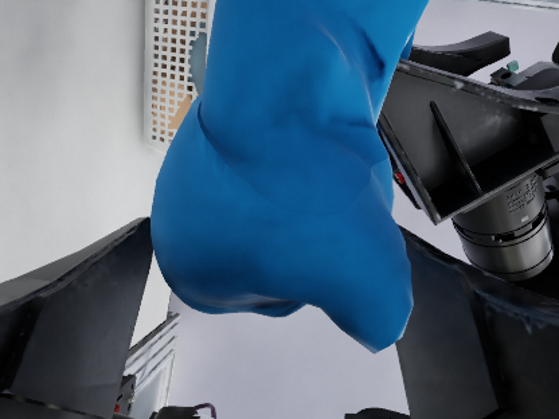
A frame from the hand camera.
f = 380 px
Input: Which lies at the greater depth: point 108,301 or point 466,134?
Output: Out of point 108,301 and point 466,134, the one further from the camera is point 466,134.
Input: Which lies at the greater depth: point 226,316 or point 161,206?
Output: Out of point 226,316 and point 161,206, the one further from the camera is point 226,316.
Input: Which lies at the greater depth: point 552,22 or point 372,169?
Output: Out of point 552,22 and point 372,169, the one further from the camera is point 552,22.
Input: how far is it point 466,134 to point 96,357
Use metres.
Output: Point 96,357 lies at a distance from point 466,134 of about 0.166m.
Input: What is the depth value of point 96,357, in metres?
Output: Point 96,357 lies at roughly 0.102m from the camera.
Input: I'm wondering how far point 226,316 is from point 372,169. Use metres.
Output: Measured point to point, point 372,169 and point 226,316 are 0.767m apart.
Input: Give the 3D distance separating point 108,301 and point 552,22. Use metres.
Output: A straight line from point 108,301 to point 552,22 would be 0.862m long.
